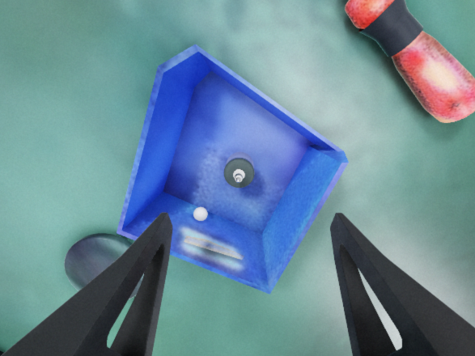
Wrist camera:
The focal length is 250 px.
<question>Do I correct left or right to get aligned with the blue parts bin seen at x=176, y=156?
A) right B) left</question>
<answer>B)</answer>
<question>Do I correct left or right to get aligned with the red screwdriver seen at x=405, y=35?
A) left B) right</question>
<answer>B)</answer>
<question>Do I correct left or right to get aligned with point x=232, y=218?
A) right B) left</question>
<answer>B)</answer>
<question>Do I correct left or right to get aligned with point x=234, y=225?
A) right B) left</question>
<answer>B)</answer>
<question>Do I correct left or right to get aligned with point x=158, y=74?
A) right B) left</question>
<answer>B)</answer>
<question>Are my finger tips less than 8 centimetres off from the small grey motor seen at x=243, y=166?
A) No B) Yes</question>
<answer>B)</answer>
